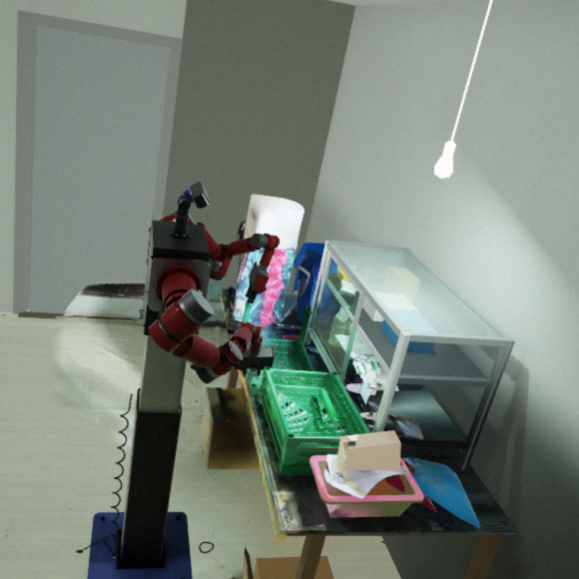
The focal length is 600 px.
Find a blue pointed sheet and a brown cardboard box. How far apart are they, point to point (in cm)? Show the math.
Blue pointed sheet: pixel (446, 480), depth ≈ 192.7 cm
Brown cardboard box: pixel (382, 454), depth ≈ 183.8 cm
Difference across the image ≈ 25.1 cm
Depth difference = 192.7 − 183.8 = 8.9 cm
Distance = √(difference across the image² + depth difference²) = √(25.1² + 8.9²) = 26.6 cm
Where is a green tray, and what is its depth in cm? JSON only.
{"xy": [314, 440], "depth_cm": 190.4}
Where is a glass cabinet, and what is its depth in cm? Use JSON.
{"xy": [336, 283], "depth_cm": 249.4}
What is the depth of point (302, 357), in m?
2.655
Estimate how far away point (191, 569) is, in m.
2.501
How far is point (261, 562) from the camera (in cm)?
238.1
